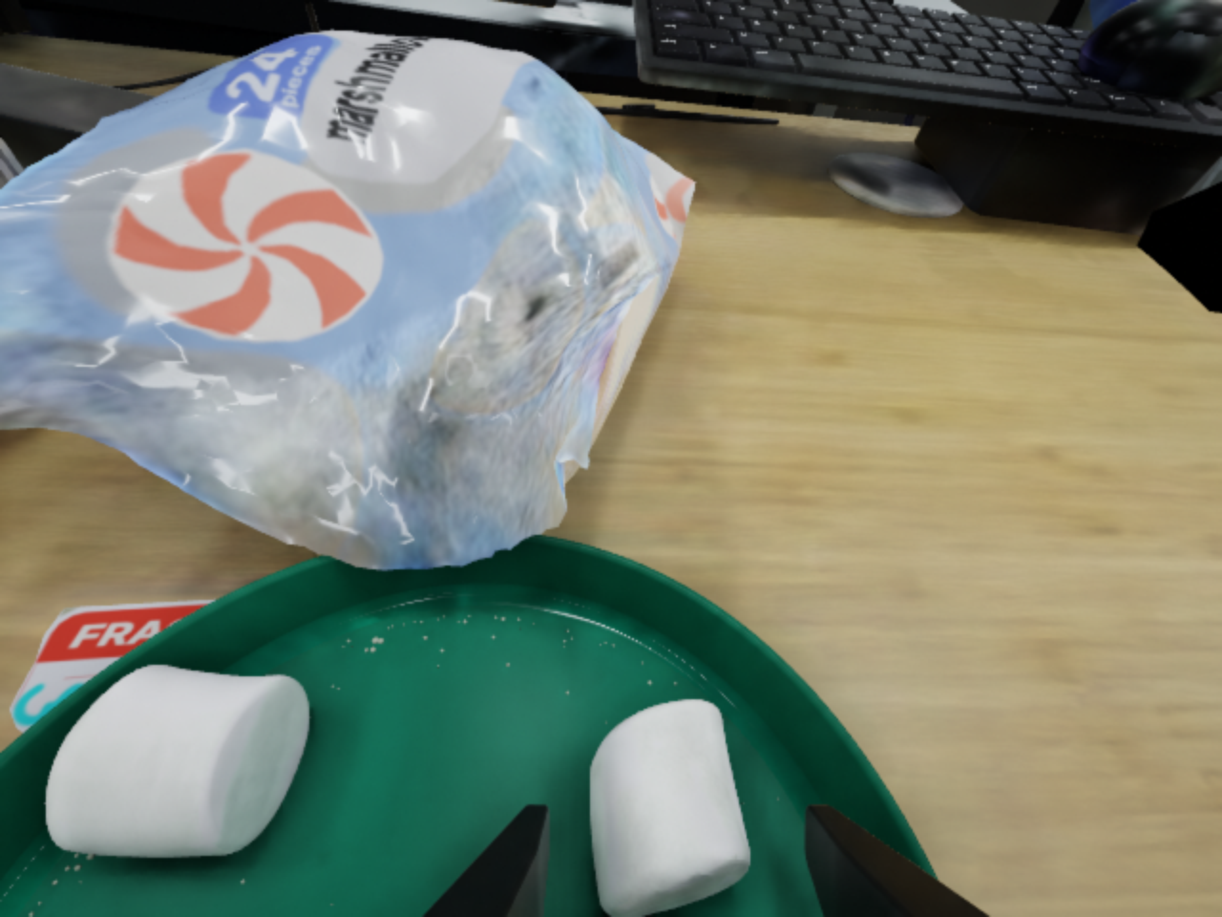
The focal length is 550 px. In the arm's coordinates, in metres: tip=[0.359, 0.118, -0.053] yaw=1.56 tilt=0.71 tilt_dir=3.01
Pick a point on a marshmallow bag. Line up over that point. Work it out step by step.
Marshmallow bag: pixel (266, 341)
Going straight down, the gripper lands at: (658, 842)
Gap right in the picture ≈ -0.094 m
Gap up in the picture ≈ 0.091 m
Picture right, in the arm's axes = (cos(yaw), sin(yaw)) = (cos(1.56), sin(1.56)) = (0.011, 1.000)
Picture up, in the arm's axes = (-sin(yaw), cos(yaw)) = (-1.000, 0.011)
Move = gap right × picture right + gap up × picture up = -0.094 × (0.011, 1.000) + 0.091 × (-1.000, 0.011) = (-0.092, -0.093) m
New position = tip + move = (0.359, 0.118) + (-0.092, -0.093) = (0.267, 0.025) m
Distance to move = √((-0.092)² + (-0.093)²) = 0.131 m
Lined up to begin with (within 0.02 m)? 0.131 ≥ 0.02, so no
